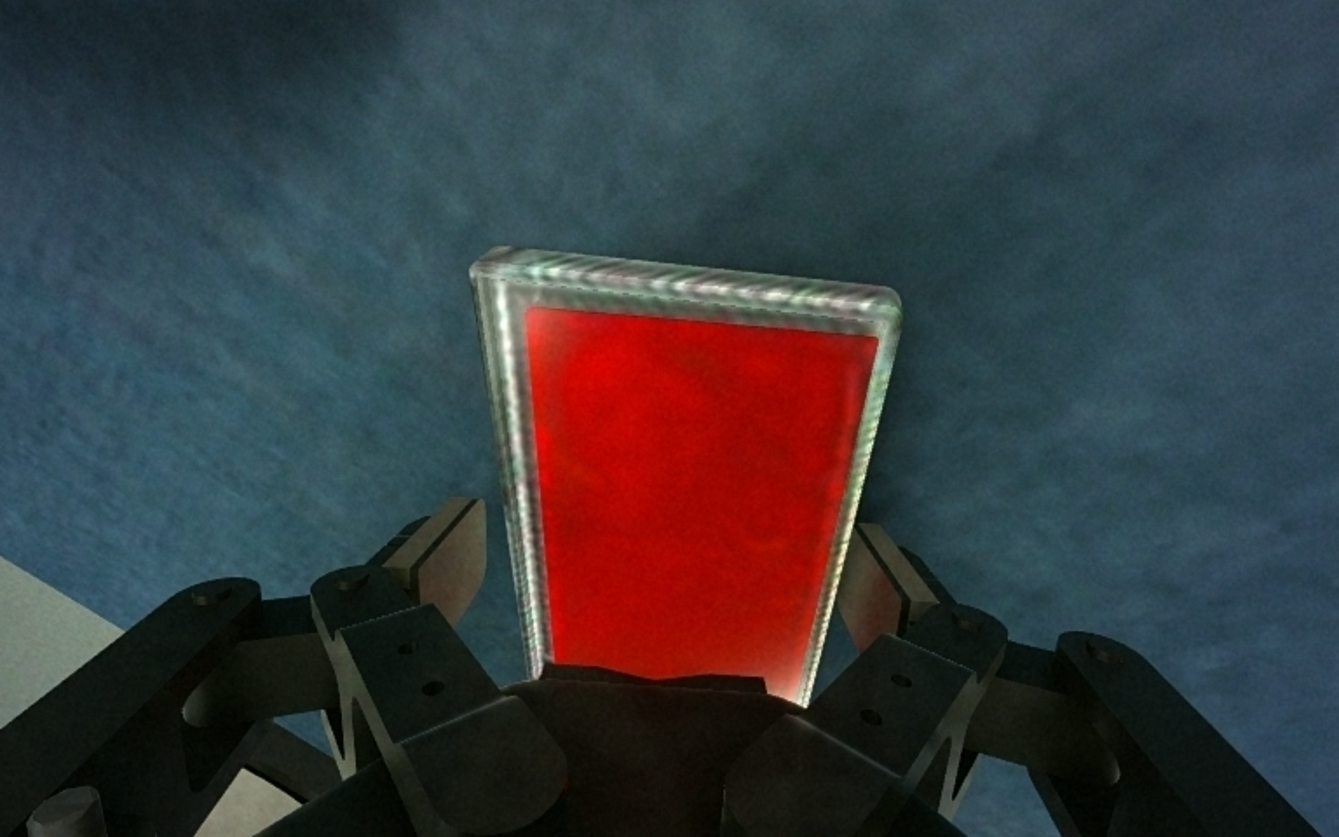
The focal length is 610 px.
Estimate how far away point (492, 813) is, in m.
0.051
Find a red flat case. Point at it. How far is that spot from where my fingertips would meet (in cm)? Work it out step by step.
Where the fingertips would meet: at (663, 537), depth ~ 15.1 cm
Red flat case: at (682, 478), depth ~ 13.4 cm
Forward = object depth - fingertip depth = 13.4 - 15.1 = -1.7 cm
Right of the fingertips ~ 0.4 cm
Down from the fingertips ~ -1.6 cm
Total distance = sqrt(forward**2 + right**2 + down**2) = sqrt((-1.7)**2 + 0.4**2 + (-1.6)**2) = 2.4 cm
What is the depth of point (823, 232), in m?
0.115
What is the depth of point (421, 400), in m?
0.152
